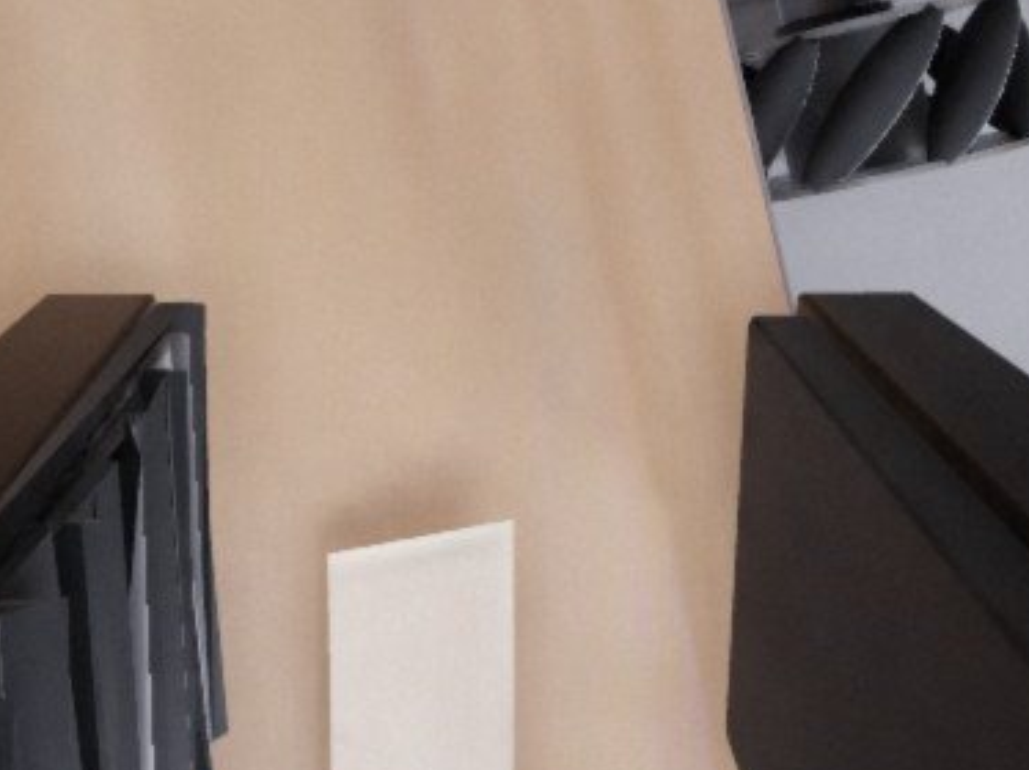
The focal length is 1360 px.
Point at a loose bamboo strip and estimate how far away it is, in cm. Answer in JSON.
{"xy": [444, 636], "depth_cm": 9.4}
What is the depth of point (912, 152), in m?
0.684
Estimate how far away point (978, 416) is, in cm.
5.7
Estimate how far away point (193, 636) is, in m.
0.074
